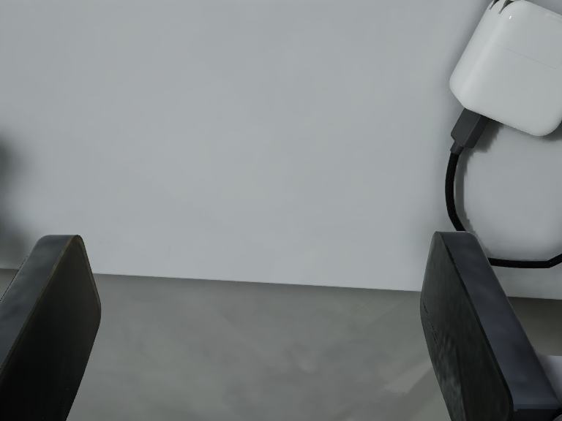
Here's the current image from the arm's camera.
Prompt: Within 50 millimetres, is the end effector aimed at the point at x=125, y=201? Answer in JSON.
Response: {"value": false}

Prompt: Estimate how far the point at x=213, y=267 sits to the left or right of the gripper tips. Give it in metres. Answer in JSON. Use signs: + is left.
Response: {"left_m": 0.035}

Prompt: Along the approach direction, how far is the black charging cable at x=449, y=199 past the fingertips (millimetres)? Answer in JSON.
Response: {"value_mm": 124}

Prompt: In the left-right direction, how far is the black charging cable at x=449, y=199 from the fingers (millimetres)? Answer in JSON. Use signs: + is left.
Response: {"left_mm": -85}

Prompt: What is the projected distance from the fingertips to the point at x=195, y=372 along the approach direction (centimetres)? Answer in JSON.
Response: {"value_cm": 14.1}

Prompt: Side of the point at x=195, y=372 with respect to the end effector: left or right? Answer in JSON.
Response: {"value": "left"}

